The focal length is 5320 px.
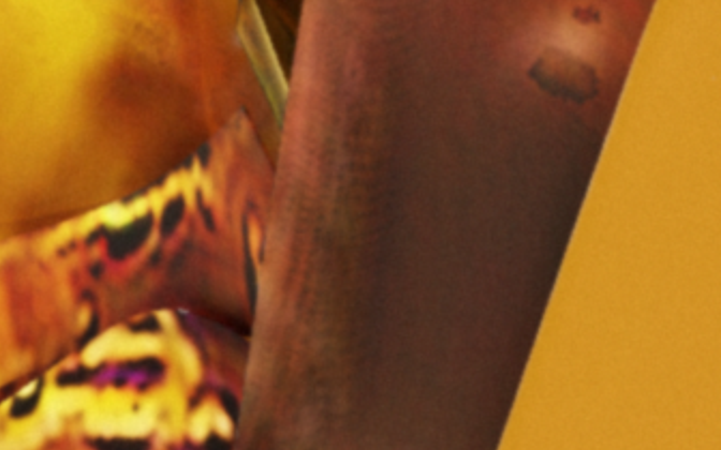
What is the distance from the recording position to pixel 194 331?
729 millimetres

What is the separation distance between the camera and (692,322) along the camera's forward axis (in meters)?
0.643

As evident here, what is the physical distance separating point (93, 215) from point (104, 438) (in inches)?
1.30

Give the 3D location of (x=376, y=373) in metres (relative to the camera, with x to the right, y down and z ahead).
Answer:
(0.002, 0.019, 0.667)

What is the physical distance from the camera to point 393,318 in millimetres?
666

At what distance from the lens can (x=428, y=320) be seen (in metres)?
0.666

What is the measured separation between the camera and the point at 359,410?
2.188 ft

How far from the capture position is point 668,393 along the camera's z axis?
25.37 inches

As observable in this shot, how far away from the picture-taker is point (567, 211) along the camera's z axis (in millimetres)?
659

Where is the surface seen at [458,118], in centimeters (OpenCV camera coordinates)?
(1.2, -1.3, 66.4)

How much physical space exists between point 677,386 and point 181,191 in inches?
4.39

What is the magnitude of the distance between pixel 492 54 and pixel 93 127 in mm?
116

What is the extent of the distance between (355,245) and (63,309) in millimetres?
97

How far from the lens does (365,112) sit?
664mm

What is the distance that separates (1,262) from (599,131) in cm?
13.2

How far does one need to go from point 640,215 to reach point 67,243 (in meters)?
0.127

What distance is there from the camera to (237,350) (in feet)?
2.376

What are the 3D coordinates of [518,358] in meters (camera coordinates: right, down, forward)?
(0.020, 0.017, 0.662)
